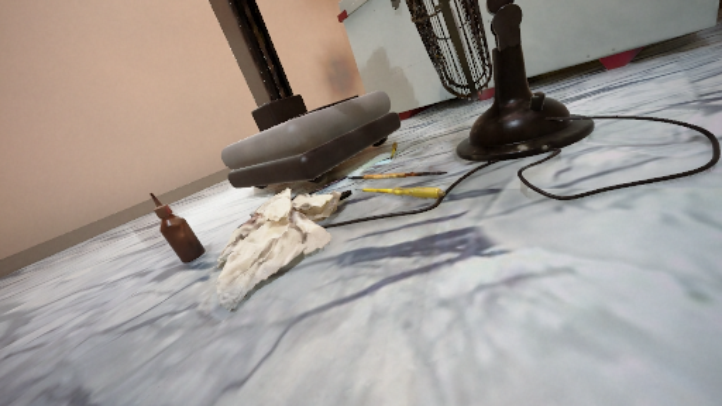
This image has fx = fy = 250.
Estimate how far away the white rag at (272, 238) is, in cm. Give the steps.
Real span ≈ 24.3 cm
Endpoints: (218, 276), (341, 192)
Span in the image = √((341 - 218)² + (276 - 192)²) = 149 px
Distance = focal length × real span / span in the image = 250 × 24.3 / 149 = 40.8 cm
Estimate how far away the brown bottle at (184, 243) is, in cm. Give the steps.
Real span ≈ 9.9 cm
Endpoints: (166, 216), (195, 259)
Span in the image = √((195 - 166)² + (259 - 216)²) = 52 px
Distance = focal length × real span / span in the image = 250 × 9.9 / 52 = 47.6 cm
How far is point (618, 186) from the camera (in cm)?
26.5
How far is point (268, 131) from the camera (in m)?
0.668
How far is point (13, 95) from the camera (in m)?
1.178
